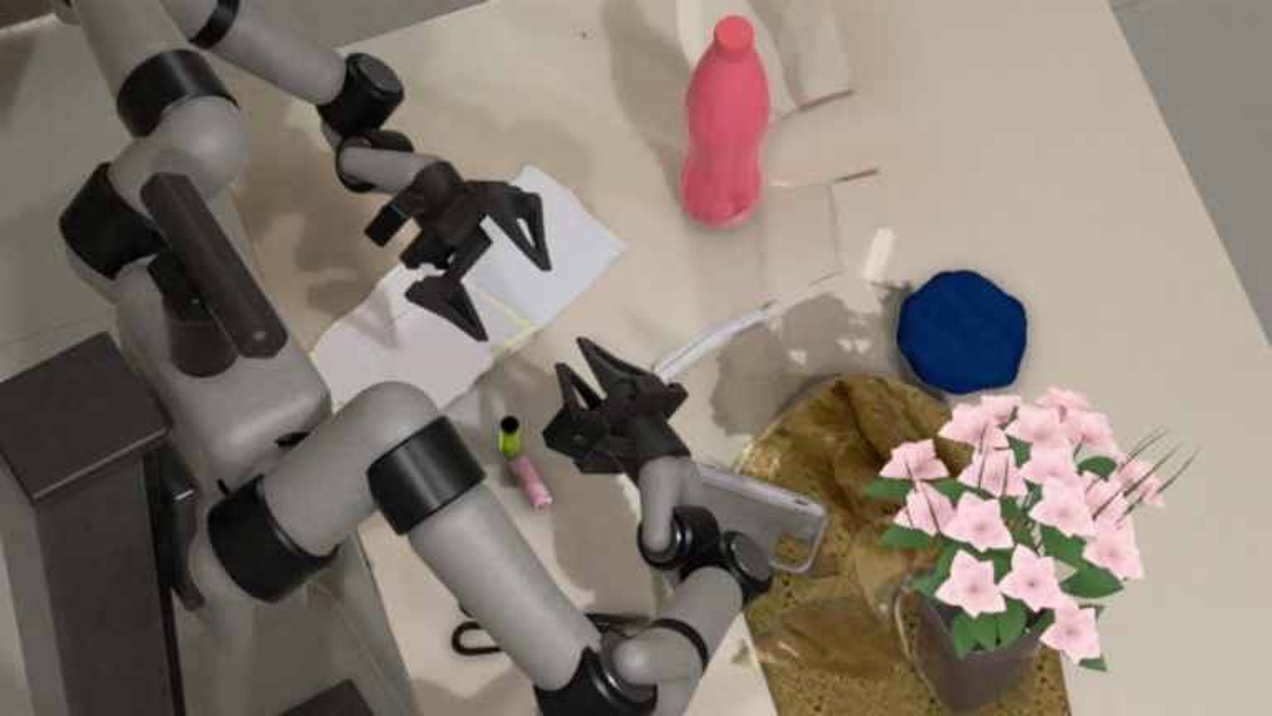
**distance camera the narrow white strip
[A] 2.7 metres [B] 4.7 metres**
B

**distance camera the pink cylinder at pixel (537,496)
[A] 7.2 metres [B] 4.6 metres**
B

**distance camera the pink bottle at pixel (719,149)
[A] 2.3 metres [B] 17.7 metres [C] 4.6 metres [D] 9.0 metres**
C

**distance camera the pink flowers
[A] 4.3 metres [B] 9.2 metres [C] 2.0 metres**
A

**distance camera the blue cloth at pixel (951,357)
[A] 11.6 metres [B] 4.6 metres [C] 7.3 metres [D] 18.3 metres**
B

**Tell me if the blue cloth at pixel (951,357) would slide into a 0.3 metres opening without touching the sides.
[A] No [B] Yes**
B

